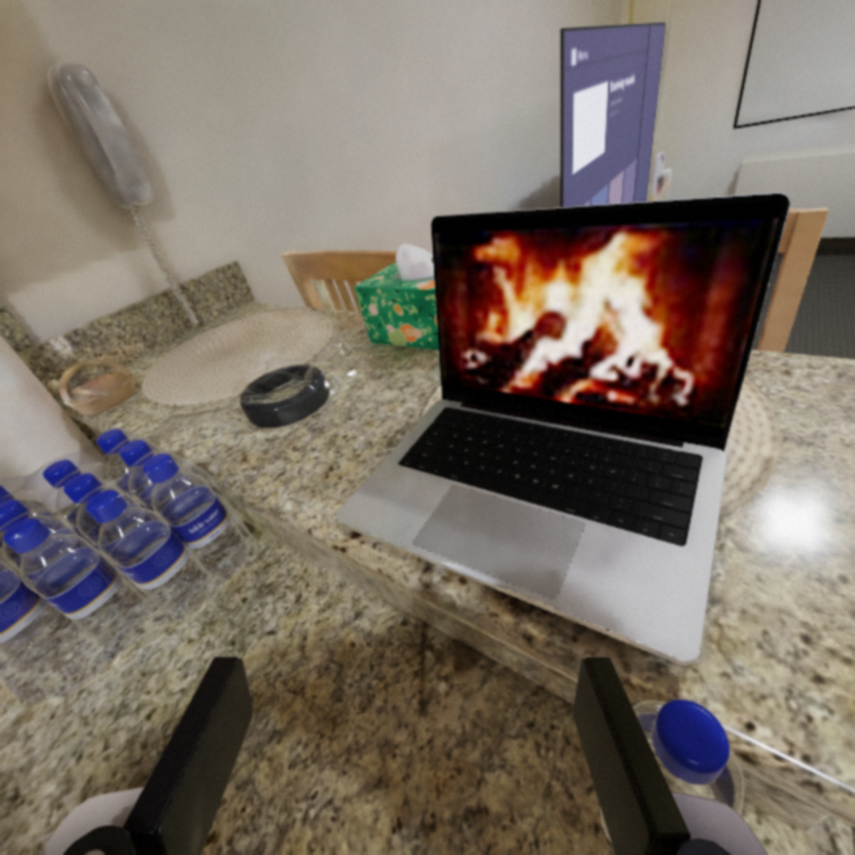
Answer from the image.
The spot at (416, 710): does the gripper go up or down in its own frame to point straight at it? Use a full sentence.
For pointing at the spot at (416, 710), the required vertical shift in the end effector's frame is down.
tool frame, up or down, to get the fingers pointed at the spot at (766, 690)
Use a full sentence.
To aim directly at the spot at (766, 690), the end effector must shift, in its own frame, down.
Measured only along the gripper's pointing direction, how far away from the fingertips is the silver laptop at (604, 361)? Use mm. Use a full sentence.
Along where the gripper points, the separation between its tips and the silver laptop at (604, 361) is 332 millimetres.
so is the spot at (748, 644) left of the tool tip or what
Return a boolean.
False
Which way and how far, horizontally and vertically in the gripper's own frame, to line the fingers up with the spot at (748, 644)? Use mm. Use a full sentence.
In gripper coordinates, pointing the fingers straight at the spot at (748, 644) calls for a shift of 218 millimetres right and 130 millimetres down.
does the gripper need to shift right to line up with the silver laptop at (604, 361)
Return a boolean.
True
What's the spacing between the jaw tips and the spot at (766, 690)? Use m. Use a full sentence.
Right now, the spot at (766, 690) is 0.273 metres from the gripper tips.
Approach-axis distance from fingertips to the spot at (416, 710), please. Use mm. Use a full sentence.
The along-axis distance from the fingertips to the spot at (416, 710) works out to 192 millimetres.
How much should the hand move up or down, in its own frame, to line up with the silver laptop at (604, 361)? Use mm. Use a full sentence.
For the arm to point straight at the silver laptop at (604, 361), its up/down shift in the gripper's frame is 21 millimetres up.
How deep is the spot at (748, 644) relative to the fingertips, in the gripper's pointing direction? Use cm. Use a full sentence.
The gripper's remaining advance to be level with the spot at (748, 644) is 12.6 centimetres.
